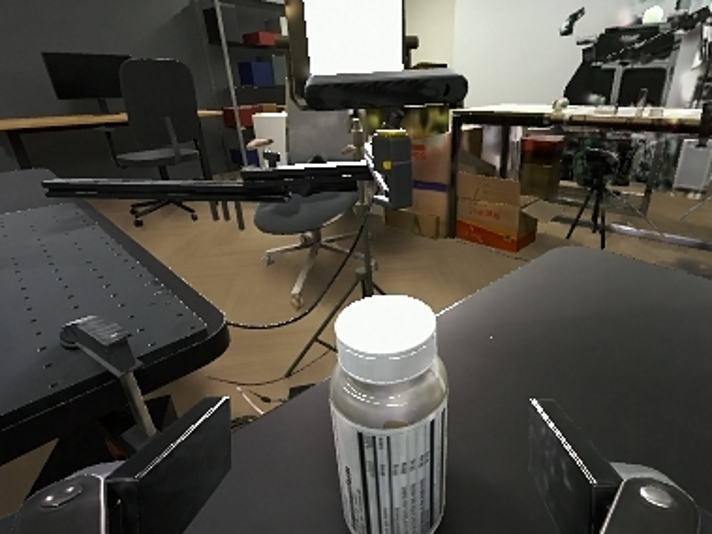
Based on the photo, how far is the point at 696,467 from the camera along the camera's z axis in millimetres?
185

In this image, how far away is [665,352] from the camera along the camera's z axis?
0.261 m

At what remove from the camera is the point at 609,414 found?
22.1cm

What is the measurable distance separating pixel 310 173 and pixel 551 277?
44.7 centimetres

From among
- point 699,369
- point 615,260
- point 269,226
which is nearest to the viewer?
point 699,369

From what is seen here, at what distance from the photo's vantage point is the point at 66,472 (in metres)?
0.814

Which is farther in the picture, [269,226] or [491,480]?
[269,226]

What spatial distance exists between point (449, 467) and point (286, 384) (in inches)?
47.77

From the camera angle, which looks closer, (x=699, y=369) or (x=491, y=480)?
(x=491, y=480)

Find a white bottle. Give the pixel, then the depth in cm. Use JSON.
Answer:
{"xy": [380, 424], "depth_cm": 14.1}

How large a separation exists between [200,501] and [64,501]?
37mm

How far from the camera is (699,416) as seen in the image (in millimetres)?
210

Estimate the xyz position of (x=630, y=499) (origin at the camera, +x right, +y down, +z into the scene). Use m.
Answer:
(0.046, 0.038, 0.059)

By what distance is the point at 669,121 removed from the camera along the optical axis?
52.98 inches

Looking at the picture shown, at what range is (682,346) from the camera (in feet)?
0.865

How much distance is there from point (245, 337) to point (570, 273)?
4.707ft

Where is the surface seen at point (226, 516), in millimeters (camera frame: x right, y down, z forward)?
(-58, 120, 205)

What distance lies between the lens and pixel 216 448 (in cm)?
11.0
